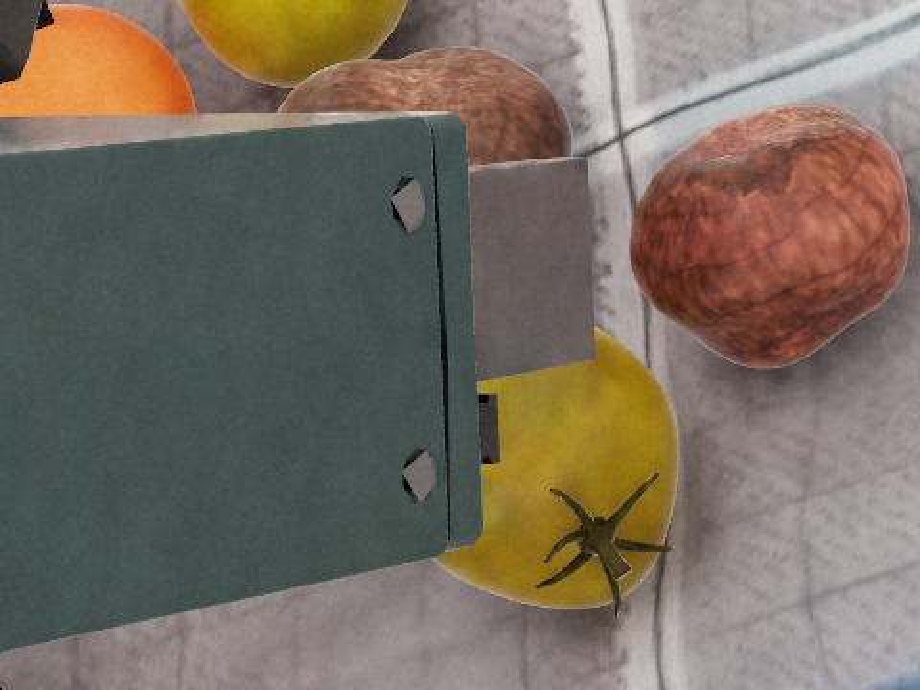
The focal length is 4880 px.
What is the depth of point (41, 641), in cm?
43.3
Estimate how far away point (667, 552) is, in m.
0.628
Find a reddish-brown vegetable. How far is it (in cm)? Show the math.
Pixel: (807, 188)
Opposite edges: (661, 312), (890, 147)
Apparent span = sqrt((890 - 661)^2 + (312 - 147)^2) = 282 px
True span ≈ 3.6 cm
Depth = focal length * true span / apparent span = 4880 * 3.6 / 282 = 62.3 cm
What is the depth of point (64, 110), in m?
0.686
